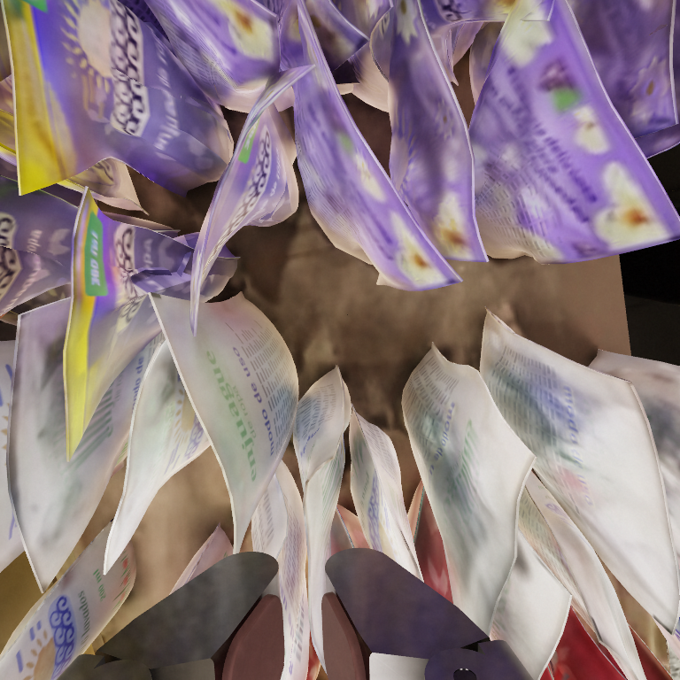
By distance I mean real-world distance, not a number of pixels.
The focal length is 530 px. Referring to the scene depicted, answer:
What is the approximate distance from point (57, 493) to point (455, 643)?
0.179 meters

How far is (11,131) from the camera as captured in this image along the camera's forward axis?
0.212m

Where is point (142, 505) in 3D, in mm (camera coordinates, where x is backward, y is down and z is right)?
(-235, 73, -88)

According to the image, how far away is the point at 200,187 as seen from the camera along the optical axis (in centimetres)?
35.1

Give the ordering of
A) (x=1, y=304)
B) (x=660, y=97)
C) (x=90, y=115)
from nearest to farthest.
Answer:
(x=660, y=97), (x=90, y=115), (x=1, y=304)

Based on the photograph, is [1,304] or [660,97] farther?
[1,304]

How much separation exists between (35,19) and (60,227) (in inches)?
3.64

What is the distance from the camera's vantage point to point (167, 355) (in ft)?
0.715

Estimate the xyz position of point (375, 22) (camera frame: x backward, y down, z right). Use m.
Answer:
(-0.164, -0.099, 0.011)

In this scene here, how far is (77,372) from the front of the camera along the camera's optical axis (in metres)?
0.187

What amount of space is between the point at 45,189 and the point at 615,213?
0.953 ft

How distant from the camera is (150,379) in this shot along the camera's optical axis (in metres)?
0.202

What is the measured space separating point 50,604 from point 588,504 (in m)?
0.300

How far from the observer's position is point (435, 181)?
178mm

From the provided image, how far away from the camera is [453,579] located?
245 mm

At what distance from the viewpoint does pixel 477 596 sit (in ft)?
0.667

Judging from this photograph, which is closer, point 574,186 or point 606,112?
point 606,112

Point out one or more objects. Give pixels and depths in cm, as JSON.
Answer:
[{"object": "white sachet", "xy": [253, 410], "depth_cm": 24.8}, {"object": "pouch", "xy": [127, 319], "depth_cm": 23.3}]
